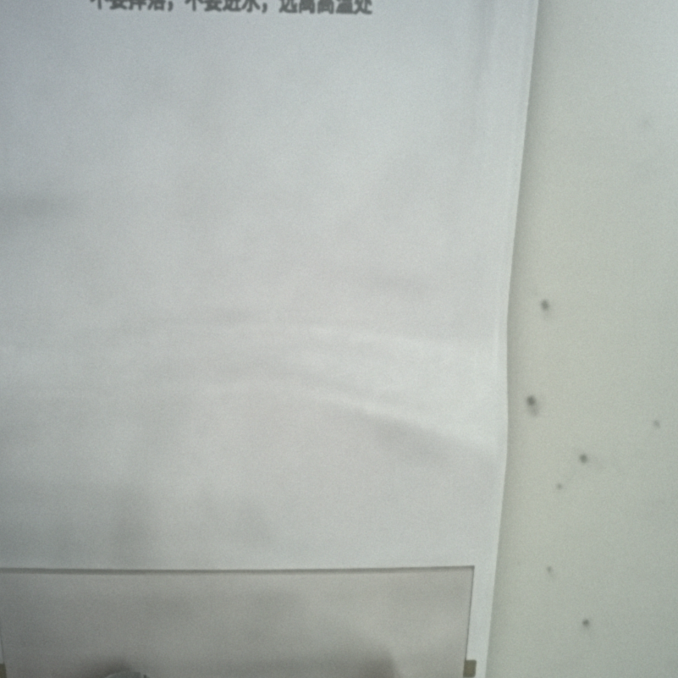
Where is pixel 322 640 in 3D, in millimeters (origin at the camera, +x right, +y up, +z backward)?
(-2, -30, -85)

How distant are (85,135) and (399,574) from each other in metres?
0.05

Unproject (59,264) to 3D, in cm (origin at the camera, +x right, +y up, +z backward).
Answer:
(-2.6, 0.7, -7.8)

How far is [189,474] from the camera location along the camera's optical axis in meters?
0.08

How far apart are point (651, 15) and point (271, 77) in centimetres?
4.4

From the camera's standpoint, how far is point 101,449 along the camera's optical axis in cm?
7.8

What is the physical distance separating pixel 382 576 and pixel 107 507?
0.090 feet

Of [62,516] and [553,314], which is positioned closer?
[62,516]

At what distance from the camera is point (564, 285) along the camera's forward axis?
0.10 meters

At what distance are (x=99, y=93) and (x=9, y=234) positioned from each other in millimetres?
15

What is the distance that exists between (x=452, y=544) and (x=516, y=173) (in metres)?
0.04

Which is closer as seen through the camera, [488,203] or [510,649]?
[488,203]

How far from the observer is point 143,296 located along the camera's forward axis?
7.9 cm

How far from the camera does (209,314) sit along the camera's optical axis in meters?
0.08

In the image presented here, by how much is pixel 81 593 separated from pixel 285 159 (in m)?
0.05

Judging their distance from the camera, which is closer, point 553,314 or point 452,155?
point 452,155

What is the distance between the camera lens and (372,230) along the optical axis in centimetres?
7.9

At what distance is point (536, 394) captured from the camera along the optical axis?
103 millimetres

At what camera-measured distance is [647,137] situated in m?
0.10

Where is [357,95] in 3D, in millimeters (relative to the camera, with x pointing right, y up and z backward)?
(2, 21, -75)

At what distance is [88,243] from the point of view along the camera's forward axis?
0.08 m
